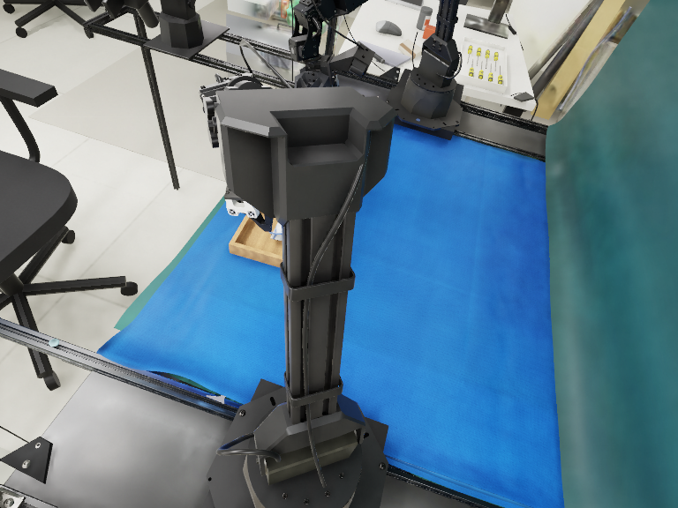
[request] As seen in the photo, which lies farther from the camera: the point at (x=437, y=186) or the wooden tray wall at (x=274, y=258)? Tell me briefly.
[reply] It's the point at (x=437, y=186).
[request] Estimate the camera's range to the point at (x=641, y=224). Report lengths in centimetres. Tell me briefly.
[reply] The depth is 65.4 centimetres.
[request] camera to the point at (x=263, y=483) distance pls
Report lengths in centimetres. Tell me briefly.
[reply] I'd estimate 40.5 centimetres.
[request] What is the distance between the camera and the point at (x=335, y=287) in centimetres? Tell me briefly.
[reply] I'd estimate 25.0 centimetres.
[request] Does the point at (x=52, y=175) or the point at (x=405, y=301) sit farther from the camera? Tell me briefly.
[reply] That would be the point at (x=52, y=175).
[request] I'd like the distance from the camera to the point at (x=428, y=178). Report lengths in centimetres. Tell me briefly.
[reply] Somewhere near 94.6 centimetres.
